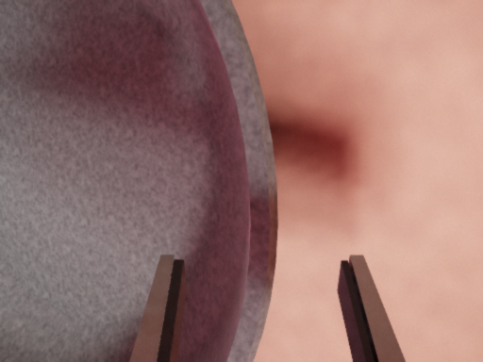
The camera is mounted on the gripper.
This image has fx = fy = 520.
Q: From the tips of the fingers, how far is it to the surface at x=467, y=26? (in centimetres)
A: 11.5 cm
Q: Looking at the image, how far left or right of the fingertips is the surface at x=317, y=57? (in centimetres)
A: 2.5 cm to the right
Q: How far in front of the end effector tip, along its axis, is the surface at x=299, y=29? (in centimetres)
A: 9.8 cm
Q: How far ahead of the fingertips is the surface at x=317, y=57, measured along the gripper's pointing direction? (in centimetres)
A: 9.1 cm
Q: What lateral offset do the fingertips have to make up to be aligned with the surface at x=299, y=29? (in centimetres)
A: 1.8 cm to the right
